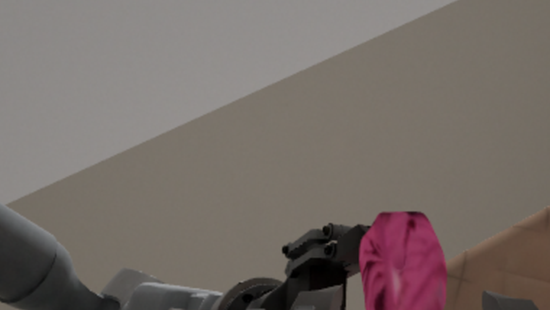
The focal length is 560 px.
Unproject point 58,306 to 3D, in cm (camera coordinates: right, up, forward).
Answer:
(-25.7, -18.6, 72.4)

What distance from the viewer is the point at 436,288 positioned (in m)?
0.23

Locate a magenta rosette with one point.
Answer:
(403,291)

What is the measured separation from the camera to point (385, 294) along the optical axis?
235mm

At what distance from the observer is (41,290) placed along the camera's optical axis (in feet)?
2.23

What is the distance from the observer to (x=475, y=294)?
775 mm

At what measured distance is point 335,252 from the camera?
29.9 centimetres

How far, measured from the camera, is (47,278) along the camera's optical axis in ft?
2.23

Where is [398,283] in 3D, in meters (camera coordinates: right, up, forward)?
(0.054, -0.056, 0.237)

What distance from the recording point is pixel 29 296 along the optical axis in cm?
67.5

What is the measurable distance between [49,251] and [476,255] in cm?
56.7

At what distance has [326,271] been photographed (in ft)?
1.06
